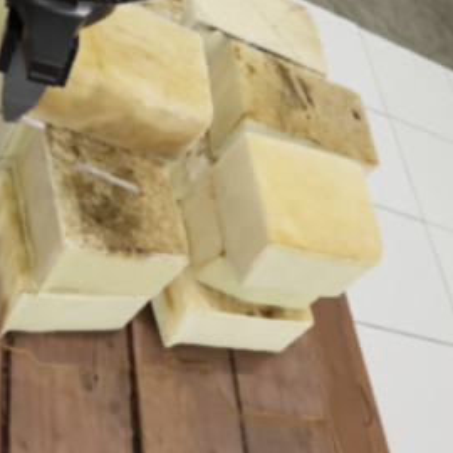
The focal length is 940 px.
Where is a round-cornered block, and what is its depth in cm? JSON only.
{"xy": [291, 215], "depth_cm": 66.3}
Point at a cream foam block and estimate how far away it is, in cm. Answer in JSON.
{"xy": [78, 252], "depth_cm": 59.9}
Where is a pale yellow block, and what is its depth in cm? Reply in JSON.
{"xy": [225, 319], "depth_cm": 71.7}
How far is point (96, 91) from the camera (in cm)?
62.9
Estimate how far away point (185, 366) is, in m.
0.722
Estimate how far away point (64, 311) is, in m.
0.646
